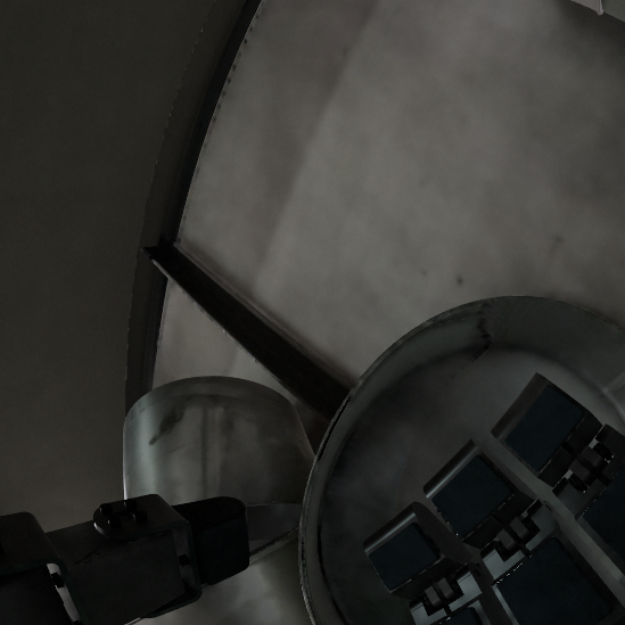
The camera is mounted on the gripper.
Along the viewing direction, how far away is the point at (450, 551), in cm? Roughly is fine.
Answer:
The point at (450, 551) sits about 9 cm away.
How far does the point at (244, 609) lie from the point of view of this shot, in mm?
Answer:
Roughly 134 mm.
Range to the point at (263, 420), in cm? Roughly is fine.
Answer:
The depth is 27 cm.
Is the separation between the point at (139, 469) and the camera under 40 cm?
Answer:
Yes.
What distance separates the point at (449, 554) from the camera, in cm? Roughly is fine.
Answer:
Estimated at 8 cm.
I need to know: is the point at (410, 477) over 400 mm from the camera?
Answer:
No.
